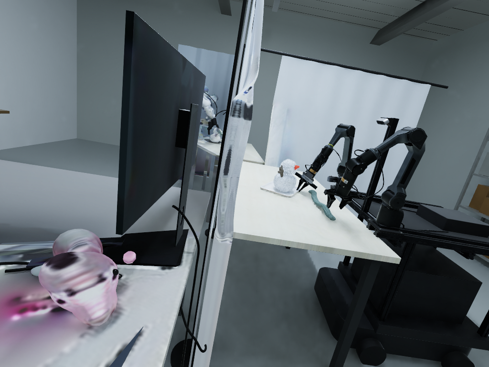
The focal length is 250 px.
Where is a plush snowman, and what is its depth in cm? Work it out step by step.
Pixel: (283, 178)
Endpoints: (280, 191), (294, 161)
Apparent size = sqrt((294 - 280)^2 + (191 - 161)^2) = 33 px
Actual size: about 19.8 cm
Depth = focal length * actual size / apparent size = 250 * 19.8 / 33 = 150.0 cm
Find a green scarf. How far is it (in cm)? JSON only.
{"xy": [318, 203], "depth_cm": 137.2}
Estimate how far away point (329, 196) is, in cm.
118.7
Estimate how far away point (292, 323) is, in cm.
153.8
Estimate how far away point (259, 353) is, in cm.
130.6
